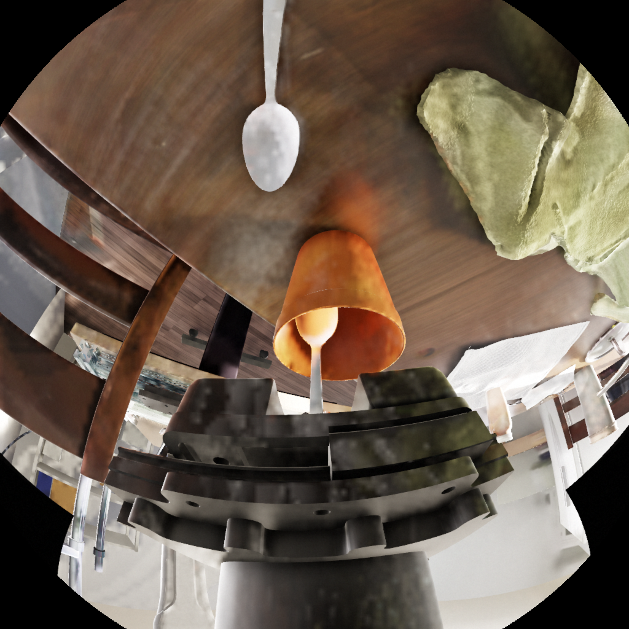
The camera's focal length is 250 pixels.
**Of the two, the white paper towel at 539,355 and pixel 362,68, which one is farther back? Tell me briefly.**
I'd go with the white paper towel at 539,355.

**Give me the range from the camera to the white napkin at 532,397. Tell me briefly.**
44.9 centimeters, roughly.

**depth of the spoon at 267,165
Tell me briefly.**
Depth: 13.3 centimeters.

